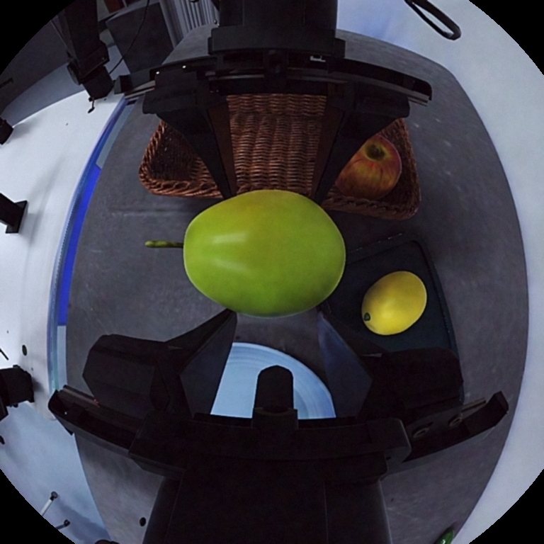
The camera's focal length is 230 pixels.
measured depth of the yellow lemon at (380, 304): 18.5 centimeters
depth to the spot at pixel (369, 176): 18.7 centimeters
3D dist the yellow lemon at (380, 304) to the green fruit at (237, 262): 14.5 centimeters
